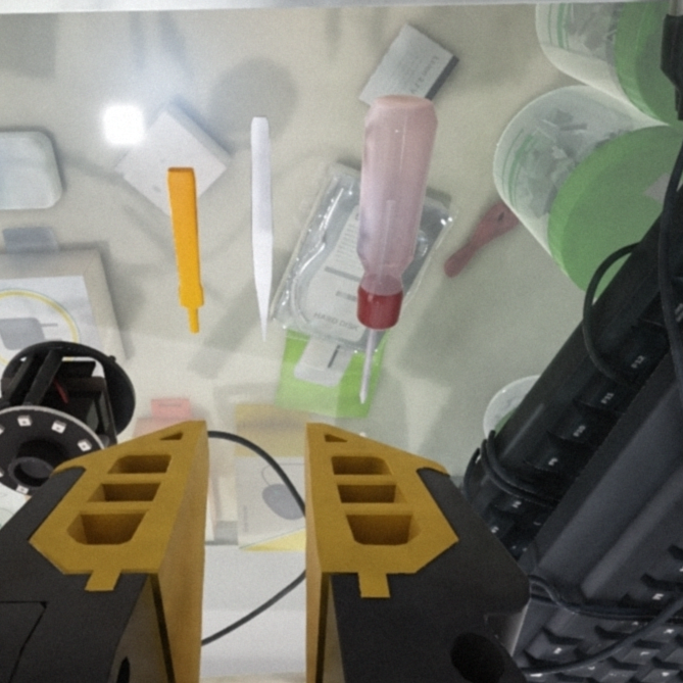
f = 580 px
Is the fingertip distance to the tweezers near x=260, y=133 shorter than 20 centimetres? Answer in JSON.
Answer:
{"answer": true}
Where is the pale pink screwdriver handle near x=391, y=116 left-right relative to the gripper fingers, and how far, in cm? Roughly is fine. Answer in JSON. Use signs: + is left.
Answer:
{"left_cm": -4}
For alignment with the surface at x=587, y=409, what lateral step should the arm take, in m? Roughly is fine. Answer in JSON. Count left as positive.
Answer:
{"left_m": -0.13}
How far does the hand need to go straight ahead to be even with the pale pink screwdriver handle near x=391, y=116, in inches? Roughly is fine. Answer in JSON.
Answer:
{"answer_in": 3}
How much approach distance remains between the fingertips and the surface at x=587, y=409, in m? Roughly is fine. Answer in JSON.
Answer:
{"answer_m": 0.08}
